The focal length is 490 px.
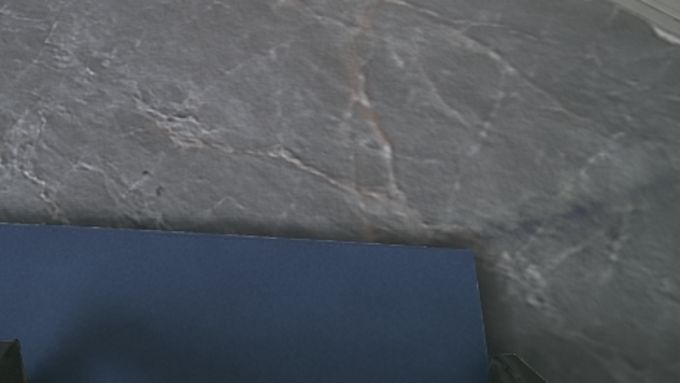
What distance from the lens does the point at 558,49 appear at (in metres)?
0.154

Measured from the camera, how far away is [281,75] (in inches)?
5.74

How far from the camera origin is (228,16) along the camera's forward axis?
15.3 centimetres

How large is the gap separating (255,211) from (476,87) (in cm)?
7.3

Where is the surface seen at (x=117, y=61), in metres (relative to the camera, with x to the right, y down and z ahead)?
(-0.073, -0.042, 0.145)

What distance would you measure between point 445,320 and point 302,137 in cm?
6.0

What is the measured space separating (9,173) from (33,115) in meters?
0.019

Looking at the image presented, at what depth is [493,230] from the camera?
0.131 m

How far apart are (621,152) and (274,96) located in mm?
94

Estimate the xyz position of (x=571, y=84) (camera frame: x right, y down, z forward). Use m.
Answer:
(0.063, -0.032, 0.149)

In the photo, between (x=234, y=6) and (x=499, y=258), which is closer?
(x=499, y=258)

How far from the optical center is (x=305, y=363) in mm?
105

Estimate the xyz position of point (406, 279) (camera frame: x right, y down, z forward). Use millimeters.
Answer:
(13, 19, 114)

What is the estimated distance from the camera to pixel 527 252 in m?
0.130

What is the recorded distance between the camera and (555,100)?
147mm

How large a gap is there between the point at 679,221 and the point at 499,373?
68mm

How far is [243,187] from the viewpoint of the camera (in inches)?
5.17

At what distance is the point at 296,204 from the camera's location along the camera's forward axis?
0.428 ft
